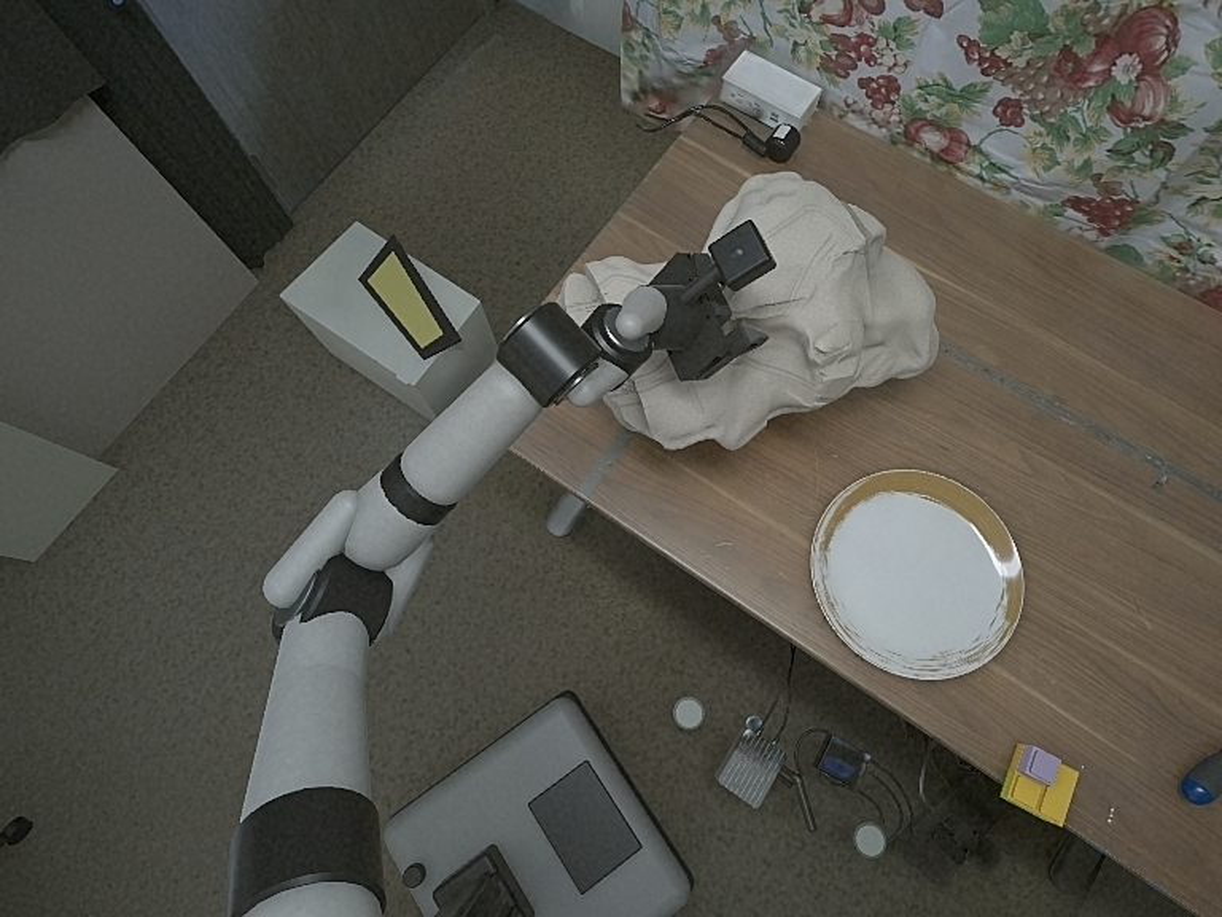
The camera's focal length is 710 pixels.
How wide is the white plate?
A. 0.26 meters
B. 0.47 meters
A. 0.26 meters

